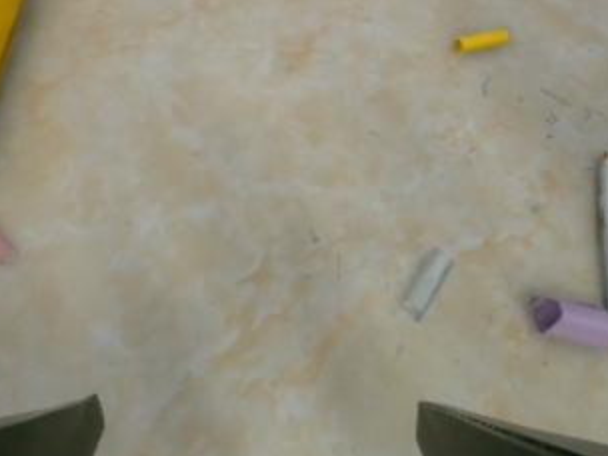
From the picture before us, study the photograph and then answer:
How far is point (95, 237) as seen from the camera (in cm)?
23.4

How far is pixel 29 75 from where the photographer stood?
10.19 inches

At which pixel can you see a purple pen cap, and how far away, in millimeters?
(595, 325), 240 millimeters

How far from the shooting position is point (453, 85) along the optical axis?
0.308 m

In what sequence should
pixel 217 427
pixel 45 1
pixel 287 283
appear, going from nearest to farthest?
1. pixel 217 427
2. pixel 287 283
3. pixel 45 1

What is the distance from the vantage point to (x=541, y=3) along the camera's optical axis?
34.9 cm

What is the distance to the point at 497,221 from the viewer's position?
27.8 centimetres

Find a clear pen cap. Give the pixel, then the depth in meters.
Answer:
(429, 289), 0.244 meters

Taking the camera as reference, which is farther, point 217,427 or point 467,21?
point 467,21

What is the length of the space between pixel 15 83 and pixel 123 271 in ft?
0.546

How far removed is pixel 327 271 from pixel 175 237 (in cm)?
9.8

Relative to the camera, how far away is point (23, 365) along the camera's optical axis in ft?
0.688

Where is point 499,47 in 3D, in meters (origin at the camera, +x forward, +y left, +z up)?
(0.326, -0.160, 0.152)

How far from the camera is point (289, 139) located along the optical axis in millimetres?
274

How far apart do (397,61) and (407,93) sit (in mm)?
31

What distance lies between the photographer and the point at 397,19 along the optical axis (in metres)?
0.321

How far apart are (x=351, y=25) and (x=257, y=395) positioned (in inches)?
11.11

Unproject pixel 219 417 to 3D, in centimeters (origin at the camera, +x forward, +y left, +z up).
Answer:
(21.9, 4.7, -10.0)

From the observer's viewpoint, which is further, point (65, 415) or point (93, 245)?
point (93, 245)
